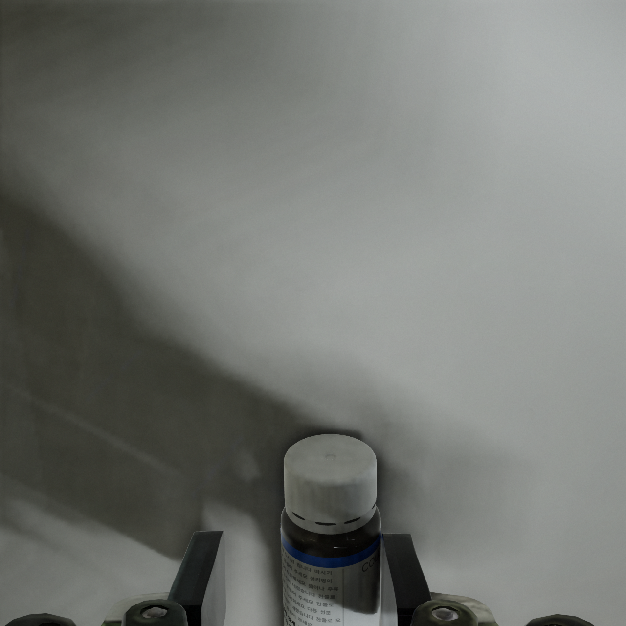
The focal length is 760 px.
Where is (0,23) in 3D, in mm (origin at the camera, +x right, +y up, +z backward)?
(-63, 58, -151)

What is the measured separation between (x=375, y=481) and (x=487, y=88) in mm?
89

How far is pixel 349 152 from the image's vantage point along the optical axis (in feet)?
0.525

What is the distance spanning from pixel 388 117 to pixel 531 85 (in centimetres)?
3.0

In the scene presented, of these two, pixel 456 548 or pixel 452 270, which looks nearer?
pixel 452 270

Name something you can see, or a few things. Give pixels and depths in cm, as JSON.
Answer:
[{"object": "white bottle", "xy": [350, 554], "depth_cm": 17.0}]

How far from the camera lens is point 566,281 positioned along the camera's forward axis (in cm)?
17.0

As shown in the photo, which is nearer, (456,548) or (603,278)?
(603,278)

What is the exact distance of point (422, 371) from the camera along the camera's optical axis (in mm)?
179

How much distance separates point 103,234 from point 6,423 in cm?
5.6

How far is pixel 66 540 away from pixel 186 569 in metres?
0.053

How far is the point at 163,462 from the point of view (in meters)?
0.188

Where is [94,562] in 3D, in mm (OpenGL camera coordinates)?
(-58, -66, -200)

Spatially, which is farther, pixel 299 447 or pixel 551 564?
pixel 551 564

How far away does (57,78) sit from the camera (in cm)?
15.5

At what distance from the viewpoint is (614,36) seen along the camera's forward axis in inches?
5.95

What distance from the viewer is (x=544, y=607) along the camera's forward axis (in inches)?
8.06

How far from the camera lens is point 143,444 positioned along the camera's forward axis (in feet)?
0.612
